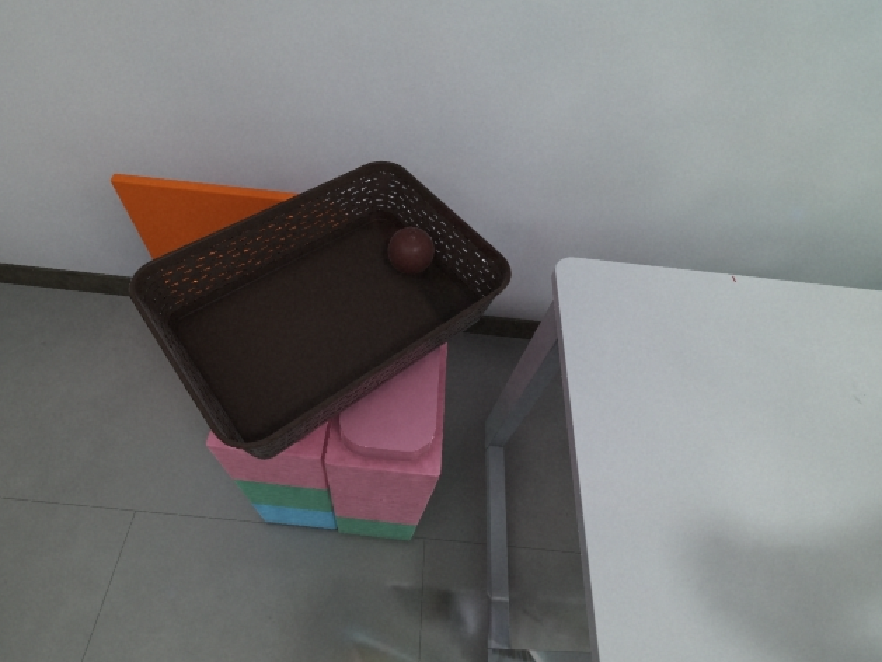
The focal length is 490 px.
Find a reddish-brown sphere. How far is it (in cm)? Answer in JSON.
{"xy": [412, 253], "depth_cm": 72.5}
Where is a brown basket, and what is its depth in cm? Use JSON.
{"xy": [299, 363], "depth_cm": 67.8}
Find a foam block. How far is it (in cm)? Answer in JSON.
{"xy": [403, 434], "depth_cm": 63.6}
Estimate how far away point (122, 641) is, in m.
0.92
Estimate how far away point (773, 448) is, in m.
0.58
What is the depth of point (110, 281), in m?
1.28
